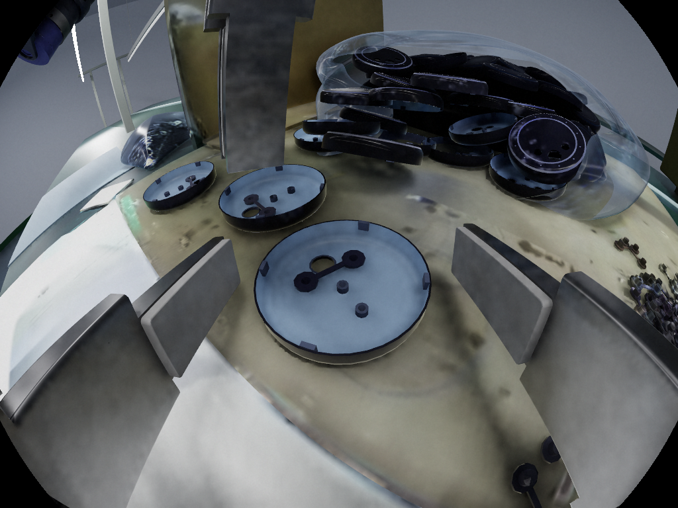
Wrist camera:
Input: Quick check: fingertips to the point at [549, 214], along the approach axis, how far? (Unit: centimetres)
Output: 5.7 centimetres
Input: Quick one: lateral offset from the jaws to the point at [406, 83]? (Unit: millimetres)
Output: 54 millimetres to the right
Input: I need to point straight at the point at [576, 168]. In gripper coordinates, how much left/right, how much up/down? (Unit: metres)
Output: 0.151 metres to the right, 0.042 metres up
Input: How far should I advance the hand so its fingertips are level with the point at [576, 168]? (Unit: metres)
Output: 0.046 metres
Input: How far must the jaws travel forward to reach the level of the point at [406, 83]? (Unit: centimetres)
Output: 14.6 centimetres
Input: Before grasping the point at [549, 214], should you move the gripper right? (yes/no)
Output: Yes
